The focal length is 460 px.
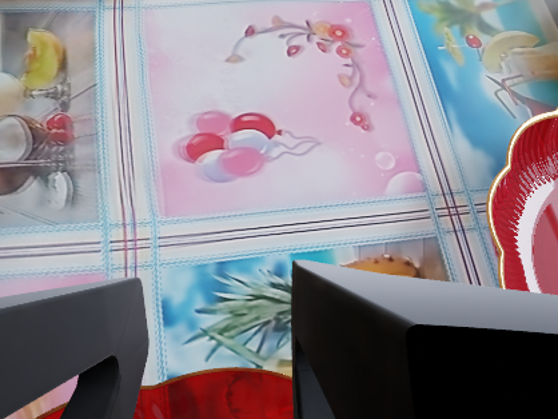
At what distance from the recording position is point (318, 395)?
6.0 cm

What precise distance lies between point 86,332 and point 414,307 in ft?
0.150

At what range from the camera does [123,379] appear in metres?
0.066

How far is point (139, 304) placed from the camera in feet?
0.245

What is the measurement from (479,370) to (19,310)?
0.040 meters

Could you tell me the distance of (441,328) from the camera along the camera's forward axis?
0.038m

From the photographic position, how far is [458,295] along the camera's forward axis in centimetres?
2.6

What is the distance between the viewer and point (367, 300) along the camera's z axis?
0.077ft

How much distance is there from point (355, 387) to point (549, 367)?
0.013 meters

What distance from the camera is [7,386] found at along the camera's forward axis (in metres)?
0.040

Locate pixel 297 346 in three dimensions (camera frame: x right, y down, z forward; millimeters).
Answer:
(3, 19, 64)

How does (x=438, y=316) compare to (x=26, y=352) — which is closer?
(x=438, y=316)

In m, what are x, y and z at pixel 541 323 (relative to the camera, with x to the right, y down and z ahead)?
(0.010, 0.004, 0.017)

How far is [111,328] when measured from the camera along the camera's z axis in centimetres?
6.2

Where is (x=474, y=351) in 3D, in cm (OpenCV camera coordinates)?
(1.5, 1.1, 3.5)

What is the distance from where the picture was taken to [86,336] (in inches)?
2.14

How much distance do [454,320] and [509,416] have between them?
0.020m
